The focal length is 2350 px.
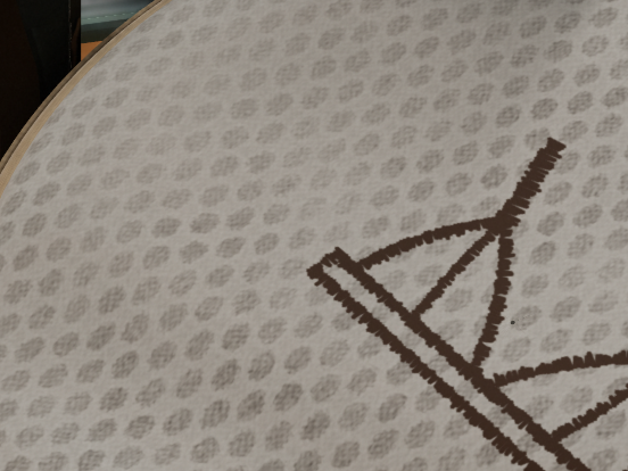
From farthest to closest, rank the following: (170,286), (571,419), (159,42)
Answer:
(159,42), (170,286), (571,419)

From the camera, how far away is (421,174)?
312 mm

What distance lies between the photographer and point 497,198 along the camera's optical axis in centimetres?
30.7

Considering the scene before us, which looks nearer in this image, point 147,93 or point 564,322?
point 564,322

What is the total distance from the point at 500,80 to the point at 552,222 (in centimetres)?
2.4

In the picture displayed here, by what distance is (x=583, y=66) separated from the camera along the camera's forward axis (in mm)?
316

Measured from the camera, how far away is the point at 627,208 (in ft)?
0.993

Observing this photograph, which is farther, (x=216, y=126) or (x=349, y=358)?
(x=216, y=126)

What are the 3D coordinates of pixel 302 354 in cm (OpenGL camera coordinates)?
(-0.2, -1.5, -29.9)

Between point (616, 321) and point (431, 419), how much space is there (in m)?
0.026

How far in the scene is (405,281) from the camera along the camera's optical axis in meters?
0.303

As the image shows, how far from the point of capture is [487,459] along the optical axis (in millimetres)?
286

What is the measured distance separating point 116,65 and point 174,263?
0.115 ft

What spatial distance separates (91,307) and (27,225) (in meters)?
0.016

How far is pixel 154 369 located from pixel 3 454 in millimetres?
22

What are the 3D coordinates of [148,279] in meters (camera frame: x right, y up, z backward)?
(-0.022, -0.006, -0.309)

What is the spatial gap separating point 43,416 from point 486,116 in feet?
0.232

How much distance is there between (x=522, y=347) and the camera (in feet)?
0.963

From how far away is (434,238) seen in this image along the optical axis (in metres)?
0.306

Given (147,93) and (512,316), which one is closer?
(512,316)

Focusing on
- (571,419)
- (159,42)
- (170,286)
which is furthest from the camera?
(159,42)

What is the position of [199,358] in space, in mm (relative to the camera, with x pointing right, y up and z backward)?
(-15, -16, -302)

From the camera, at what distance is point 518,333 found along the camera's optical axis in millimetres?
295
